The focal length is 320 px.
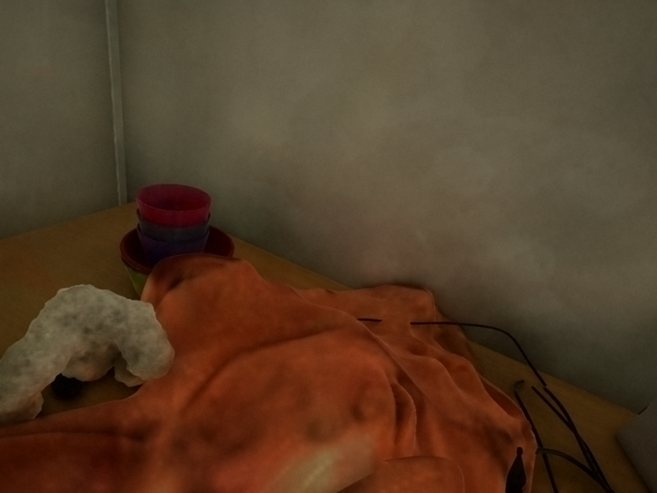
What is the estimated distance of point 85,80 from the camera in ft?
1.587

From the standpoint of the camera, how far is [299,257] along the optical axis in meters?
0.522

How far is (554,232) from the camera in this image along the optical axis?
372 mm

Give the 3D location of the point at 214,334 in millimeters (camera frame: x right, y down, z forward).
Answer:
(-103, 79, 294)

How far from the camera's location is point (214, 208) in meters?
0.551

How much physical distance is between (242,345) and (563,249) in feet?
1.208

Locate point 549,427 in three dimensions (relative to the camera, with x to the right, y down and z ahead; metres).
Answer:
(0.233, 0.191, 0.343)

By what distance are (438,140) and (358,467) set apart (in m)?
0.339

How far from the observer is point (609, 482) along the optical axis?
0.304 m

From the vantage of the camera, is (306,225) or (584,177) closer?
(584,177)

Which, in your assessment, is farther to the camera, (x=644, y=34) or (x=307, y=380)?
(x=644, y=34)

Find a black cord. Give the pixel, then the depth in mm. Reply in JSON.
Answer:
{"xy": [600, 475], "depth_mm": 286}

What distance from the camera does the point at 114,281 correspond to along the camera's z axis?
38.0 centimetres

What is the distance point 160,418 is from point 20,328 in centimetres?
17.7

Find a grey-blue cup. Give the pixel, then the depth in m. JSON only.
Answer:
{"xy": [153, 233], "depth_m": 0.337}

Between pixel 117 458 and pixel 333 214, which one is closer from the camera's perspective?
pixel 117 458

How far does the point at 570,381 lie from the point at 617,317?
10.9 cm

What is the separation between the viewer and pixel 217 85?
18.28 inches

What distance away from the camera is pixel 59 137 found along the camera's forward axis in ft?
1.584
